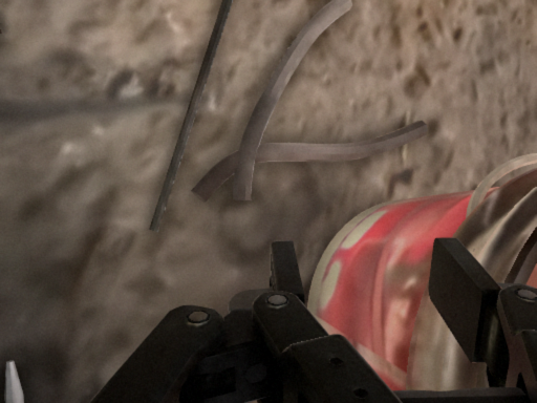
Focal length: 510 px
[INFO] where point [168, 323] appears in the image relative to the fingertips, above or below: below
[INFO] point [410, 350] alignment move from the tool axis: right 3 cm, down 5 cm
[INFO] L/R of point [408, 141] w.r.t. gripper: right
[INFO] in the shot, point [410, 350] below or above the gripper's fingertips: below
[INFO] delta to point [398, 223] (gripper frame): right 5 cm, down 4 cm, forward 13 cm
